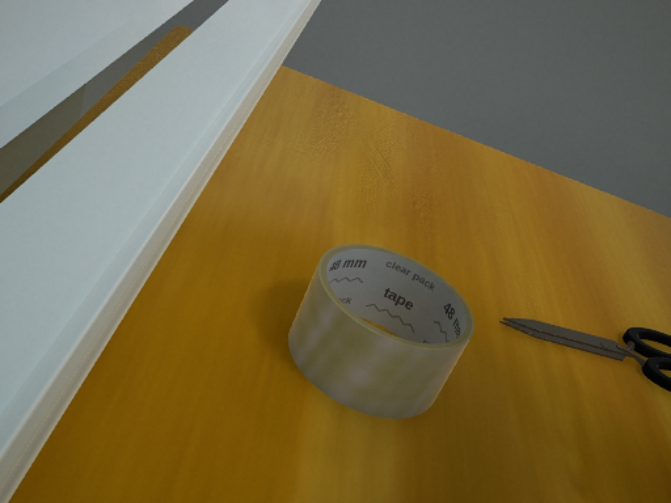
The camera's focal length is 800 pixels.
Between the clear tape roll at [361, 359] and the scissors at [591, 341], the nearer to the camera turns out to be the clear tape roll.
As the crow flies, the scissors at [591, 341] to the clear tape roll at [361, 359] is 21.9 cm.
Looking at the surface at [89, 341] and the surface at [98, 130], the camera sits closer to the surface at [89, 341].
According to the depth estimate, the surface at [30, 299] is 13.7 cm from the camera.
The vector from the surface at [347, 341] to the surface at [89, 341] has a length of 21.6 cm.
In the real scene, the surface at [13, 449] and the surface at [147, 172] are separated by 7.4 cm, point to point.
